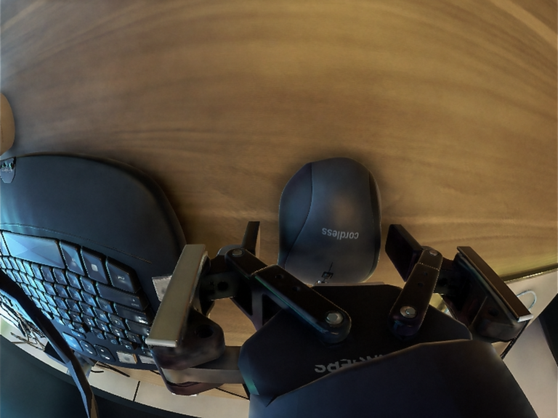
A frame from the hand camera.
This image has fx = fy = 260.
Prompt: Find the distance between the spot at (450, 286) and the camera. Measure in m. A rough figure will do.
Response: 0.11 meters.

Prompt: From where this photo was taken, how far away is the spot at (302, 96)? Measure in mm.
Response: 130 millimeters.

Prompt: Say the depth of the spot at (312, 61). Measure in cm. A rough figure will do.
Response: 12 centimeters.

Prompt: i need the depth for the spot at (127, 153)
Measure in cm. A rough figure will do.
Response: 15 centimeters.

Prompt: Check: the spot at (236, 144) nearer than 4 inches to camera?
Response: No.

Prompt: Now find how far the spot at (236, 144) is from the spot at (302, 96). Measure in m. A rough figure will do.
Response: 0.05 meters.

